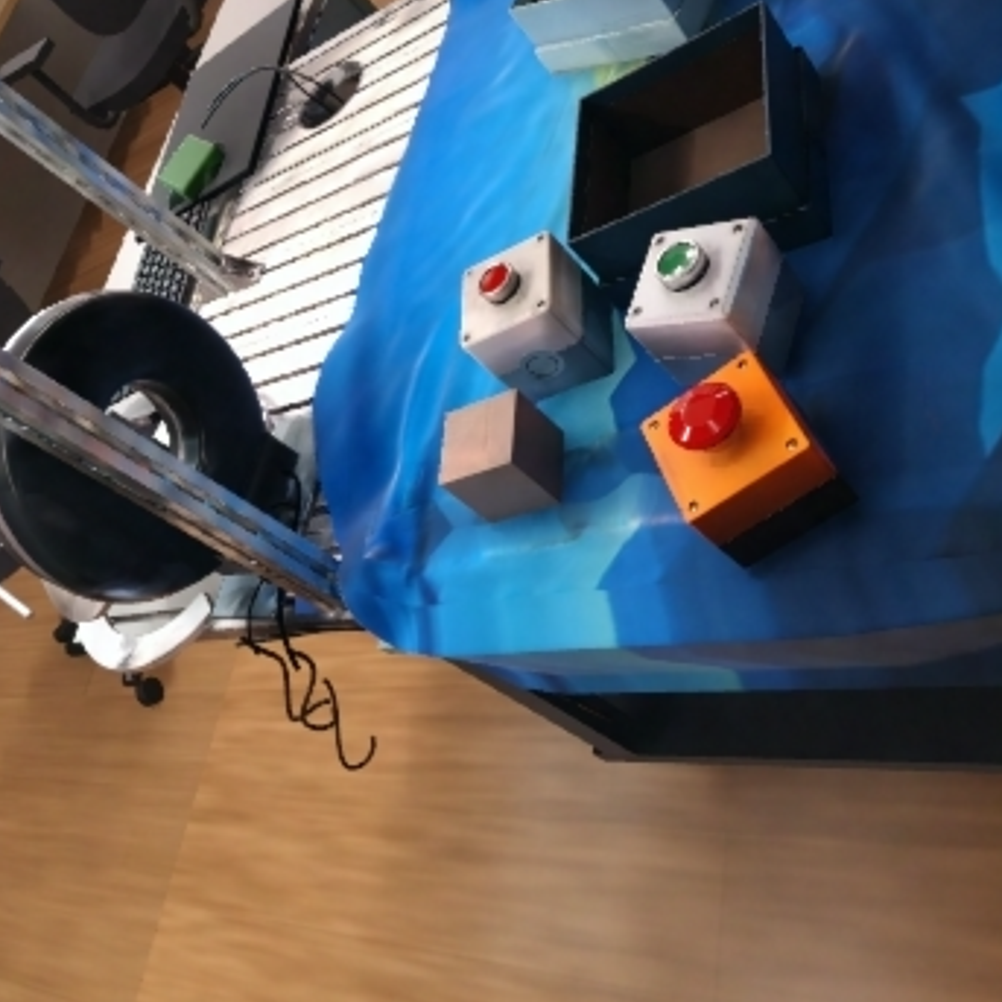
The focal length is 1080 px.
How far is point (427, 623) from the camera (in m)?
0.75
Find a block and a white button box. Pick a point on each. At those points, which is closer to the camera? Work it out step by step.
Block: at (489, 436), depth ≈ 70.6 cm
White button box: at (679, 319), depth ≈ 62.8 cm
Compare the depths: 62.8 < 70.6
Closer to the camera: white button box
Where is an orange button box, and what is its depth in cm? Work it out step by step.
Position in the image: (725, 457)
Edge pixels: (694, 389), (793, 540)
Size in pixels = sqrt((793 - 694)^2 + (540 - 389)^2) = 181 px
True size ≈ 10.1 cm
Distance = focal length * true size / size in pixels = 1080 * 10.1 / 181 = 60.3 cm
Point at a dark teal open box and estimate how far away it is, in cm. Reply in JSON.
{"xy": [690, 129], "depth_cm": 80.4}
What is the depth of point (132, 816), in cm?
207.3
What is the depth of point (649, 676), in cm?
76.3
